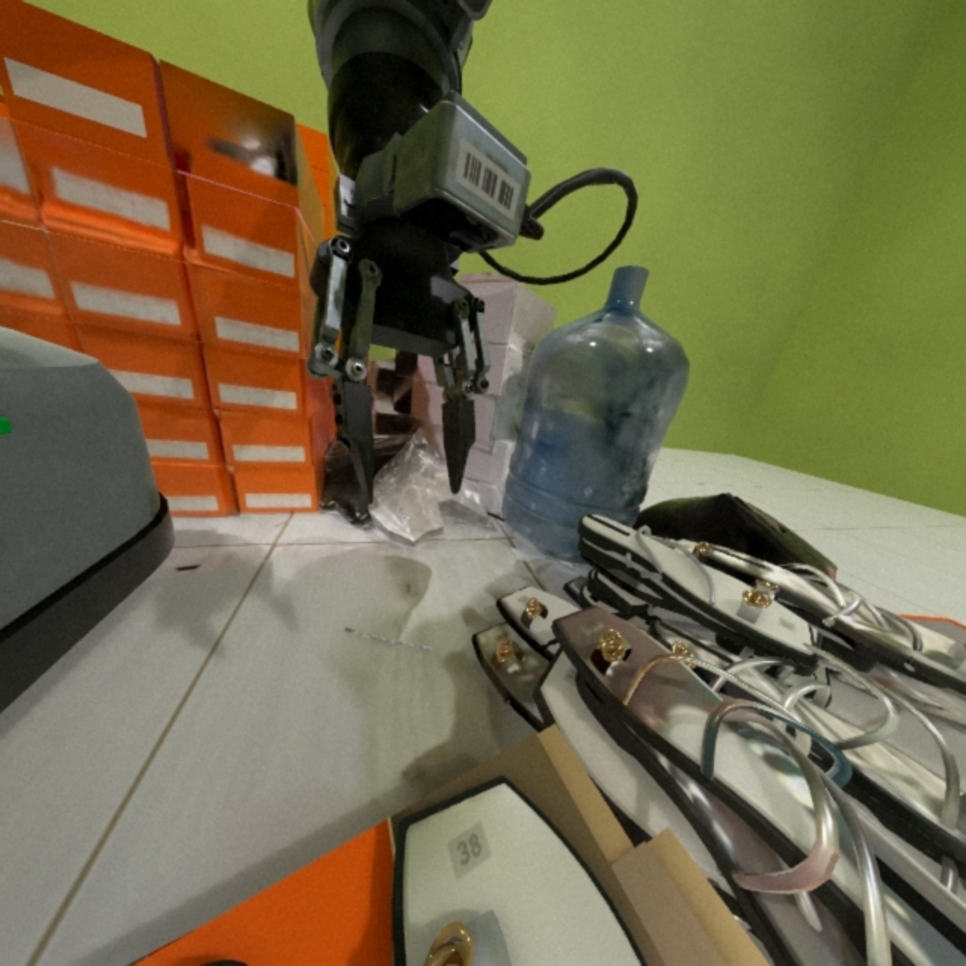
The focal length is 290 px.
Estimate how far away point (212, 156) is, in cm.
34.1
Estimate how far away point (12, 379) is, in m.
0.18
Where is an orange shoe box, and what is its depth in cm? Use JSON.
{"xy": [276, 252], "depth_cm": 38.9}
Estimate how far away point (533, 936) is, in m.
0.11
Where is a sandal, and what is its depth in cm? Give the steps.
Pixel: (906, 788)
Opposite edges: (859, 788), (916, 709)
Size in the image = sqrt((916 - 859)**2 + (788 - 709)**2) = 97 px
Real size ~ 6.9 cm
Depth = focal length * real size / size in the image = 290 * 6.9 / 97 = 20.6 cm
